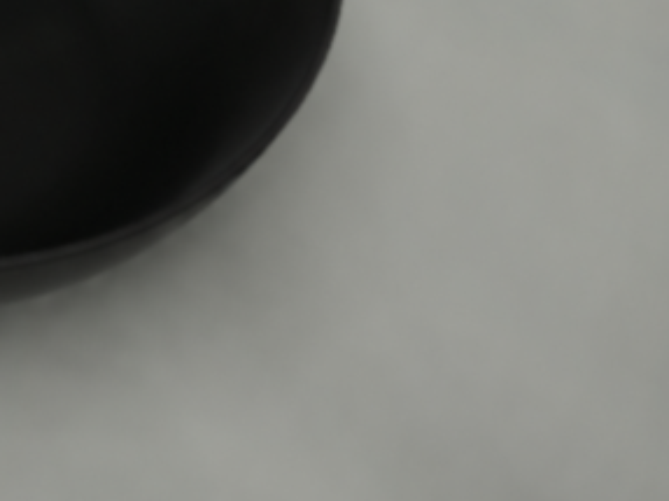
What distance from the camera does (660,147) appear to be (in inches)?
14.43

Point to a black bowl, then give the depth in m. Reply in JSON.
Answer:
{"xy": [54, 36], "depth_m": 0.327}

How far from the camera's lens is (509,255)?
0.34 meters

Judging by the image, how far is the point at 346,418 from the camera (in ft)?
1.01

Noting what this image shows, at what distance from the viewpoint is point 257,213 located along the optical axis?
325 mm

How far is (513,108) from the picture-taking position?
1.180 ft

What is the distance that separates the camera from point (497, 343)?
32.7cm

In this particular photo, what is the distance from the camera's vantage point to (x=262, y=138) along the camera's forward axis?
0.25 metres
